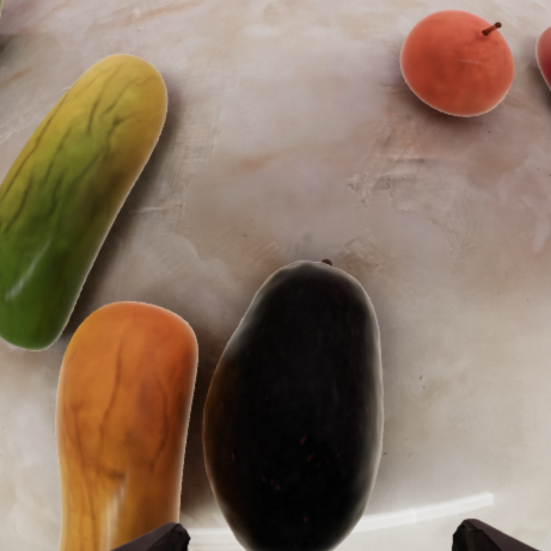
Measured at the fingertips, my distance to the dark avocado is 2.7 cm.
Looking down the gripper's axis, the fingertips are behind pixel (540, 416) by 5.8 cm.
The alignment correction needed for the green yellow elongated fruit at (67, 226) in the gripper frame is 8.3 cm left and 7.5 cm up.
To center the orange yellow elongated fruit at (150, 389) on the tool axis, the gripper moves 4.5 cm left and 2.9 cm up.
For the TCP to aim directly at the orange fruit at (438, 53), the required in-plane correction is 4.5 cm right and 14.4 cm up.
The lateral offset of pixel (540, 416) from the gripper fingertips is 8.7 cm right.
